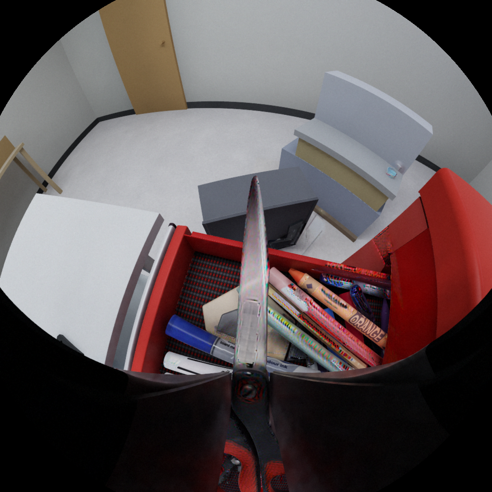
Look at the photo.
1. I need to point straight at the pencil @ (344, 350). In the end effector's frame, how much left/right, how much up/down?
Right 72 mm and down 25 mm
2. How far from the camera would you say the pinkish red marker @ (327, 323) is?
122 mm
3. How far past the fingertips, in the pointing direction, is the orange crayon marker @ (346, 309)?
56 mm
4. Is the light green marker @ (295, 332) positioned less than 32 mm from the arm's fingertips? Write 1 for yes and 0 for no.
0
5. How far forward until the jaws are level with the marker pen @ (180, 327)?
58 mm
